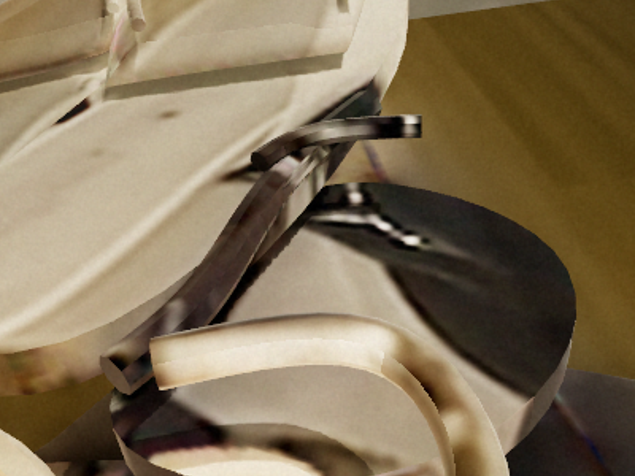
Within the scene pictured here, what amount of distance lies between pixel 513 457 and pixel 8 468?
118mm

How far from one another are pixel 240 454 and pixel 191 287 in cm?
3.3

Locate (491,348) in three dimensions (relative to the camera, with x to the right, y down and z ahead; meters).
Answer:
(0.037, 0.024, 0.162)

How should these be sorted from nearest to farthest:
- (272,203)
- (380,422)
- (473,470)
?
(473,470) < (380,422) < (272,203)

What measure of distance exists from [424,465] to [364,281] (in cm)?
5.3

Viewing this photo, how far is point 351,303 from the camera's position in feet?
0.580

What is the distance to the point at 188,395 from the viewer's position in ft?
0.519

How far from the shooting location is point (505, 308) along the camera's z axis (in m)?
0.172

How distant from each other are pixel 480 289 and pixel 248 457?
0.222ft

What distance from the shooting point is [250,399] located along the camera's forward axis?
0.156m

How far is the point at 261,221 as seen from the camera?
6.59 inches

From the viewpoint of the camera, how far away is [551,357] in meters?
0.159

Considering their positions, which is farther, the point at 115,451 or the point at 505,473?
the point at 115,451

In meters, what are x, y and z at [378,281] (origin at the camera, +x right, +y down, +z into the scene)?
(0.015, 0.011, 0.182)

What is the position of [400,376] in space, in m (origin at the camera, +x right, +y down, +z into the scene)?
(0.013, 0.022, 0.120)

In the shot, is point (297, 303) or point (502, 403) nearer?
point (502, 403)

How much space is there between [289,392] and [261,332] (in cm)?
3.5

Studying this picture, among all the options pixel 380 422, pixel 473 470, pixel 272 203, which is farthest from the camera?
pixel 272 203

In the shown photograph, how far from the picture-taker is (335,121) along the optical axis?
0.189 metres

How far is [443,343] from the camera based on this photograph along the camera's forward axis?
16.5 cm

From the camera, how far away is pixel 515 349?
0.530 ft

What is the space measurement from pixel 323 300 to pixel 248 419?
0.037 m

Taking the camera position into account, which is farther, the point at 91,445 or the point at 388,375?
the point at 91,445
